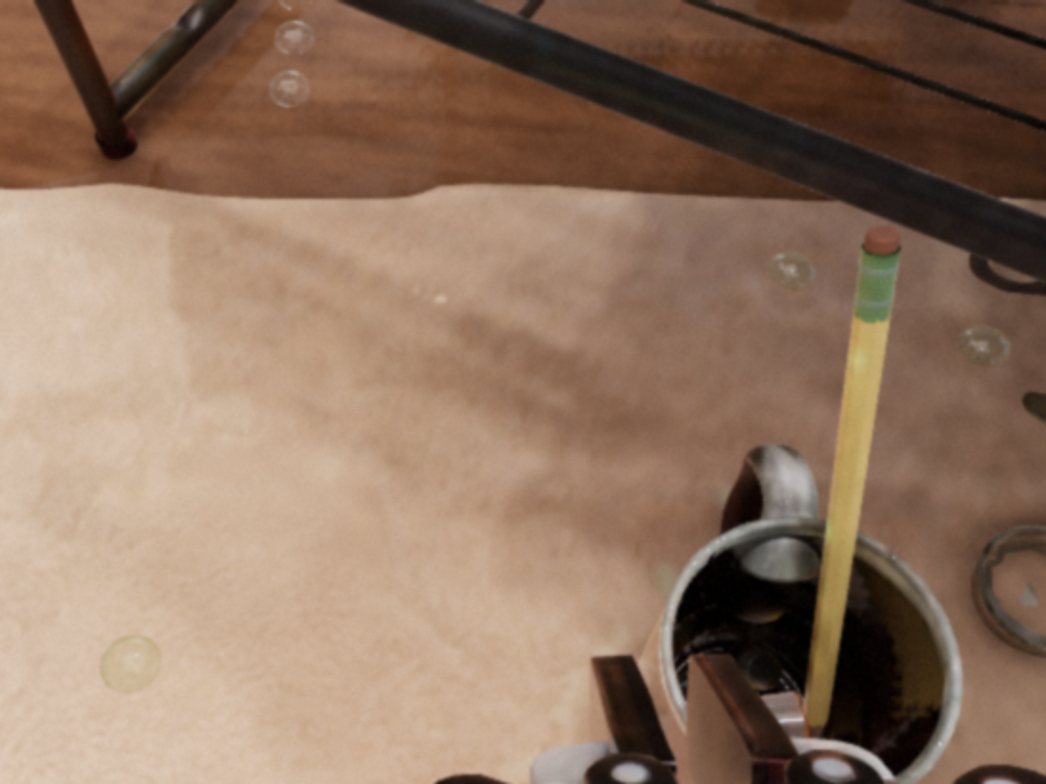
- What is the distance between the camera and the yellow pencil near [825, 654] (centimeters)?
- Approximately 27.5 centimeters.
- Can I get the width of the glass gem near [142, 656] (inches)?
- Approximately 0.7 inches.
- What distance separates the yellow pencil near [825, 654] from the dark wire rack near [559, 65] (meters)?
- Approximately 0.180 meters.
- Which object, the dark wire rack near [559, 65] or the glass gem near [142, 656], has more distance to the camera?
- The glass gem.
